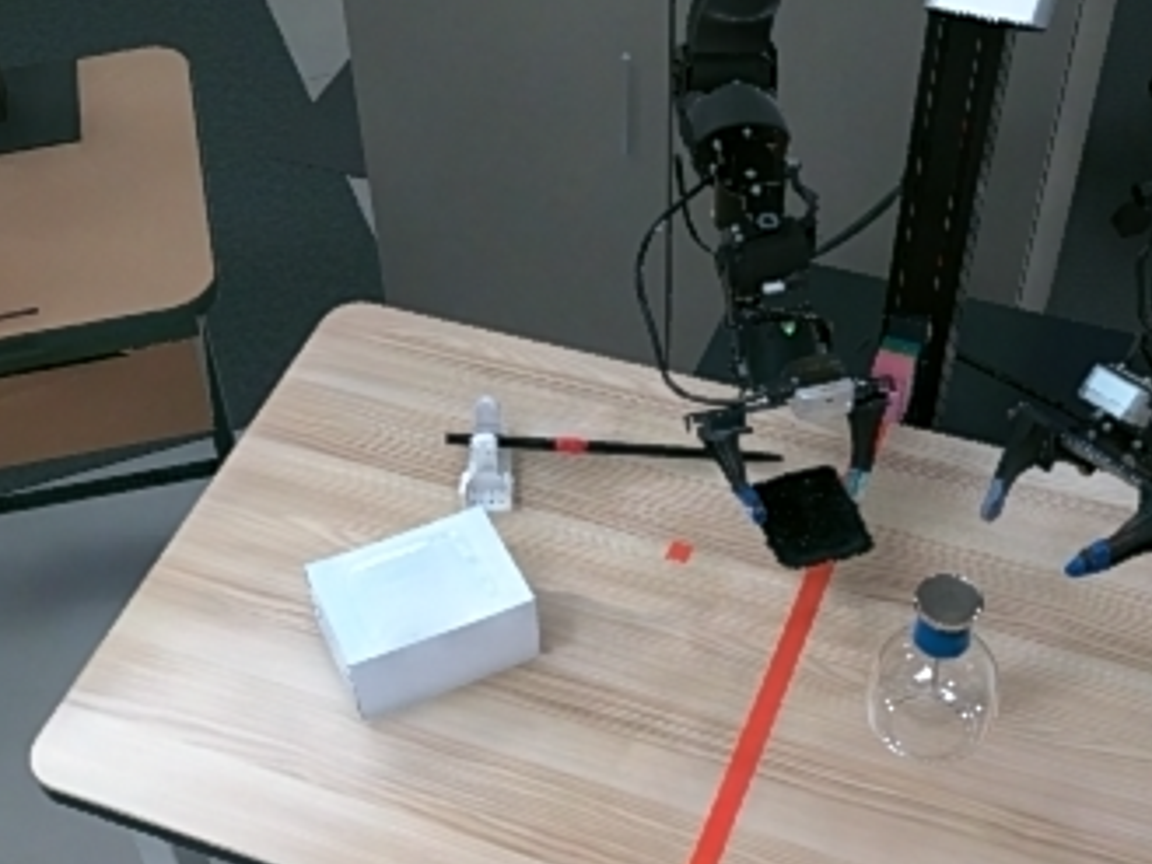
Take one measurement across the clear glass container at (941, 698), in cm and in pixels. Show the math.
True size: about 9.3 cm
Edges: (868, 686), (997, 707)
Apparent size = sqrt((997 - 868)^2 + (707 - 686)^2) = 131 px
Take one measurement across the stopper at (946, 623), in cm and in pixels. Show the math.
True size: about 6.3 cm
Edges: (943, 661), (951, 574)
Apparent size = sqrt((951 - 943)^2 + (661 - 574)^2) = 87 px
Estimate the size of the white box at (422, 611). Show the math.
True size: about 16.0 cm
Edges: (329, 645), (521, 576)
Apparent size = sqrt((521 - 329)^2 + (645 - 576)^2) = 204 px
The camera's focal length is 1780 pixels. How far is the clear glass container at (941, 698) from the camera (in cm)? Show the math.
Distance = focal length * true size / apparent size = 1780 * 9.3 / 131 = 126.4 cm
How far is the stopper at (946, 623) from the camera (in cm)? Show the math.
Distance = focal length * true size / apparent size = 1780 * 6.3 / 87 = 128.9 cm
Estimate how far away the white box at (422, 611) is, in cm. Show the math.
Distance = focal length * true size / apparent size = 1780 * 16.0 / 204 = 139.6 cm
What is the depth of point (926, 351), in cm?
157.8
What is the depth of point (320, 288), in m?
2.873
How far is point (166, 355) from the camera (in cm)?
179.9
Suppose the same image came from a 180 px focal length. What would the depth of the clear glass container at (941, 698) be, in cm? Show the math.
Distance = focal length * true size / apparent size = 180 * 9.3 / 131 = 12.8 cm
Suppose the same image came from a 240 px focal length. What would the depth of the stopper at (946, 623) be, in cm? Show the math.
Distance = focal length * true size / apparent size = 240 * 6.3 / 87 = 17.4 cm
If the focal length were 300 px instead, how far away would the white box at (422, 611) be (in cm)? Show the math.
Distance = focal length * true size / apparent size = 300 * 16.0 / 204 = 23.5 cm
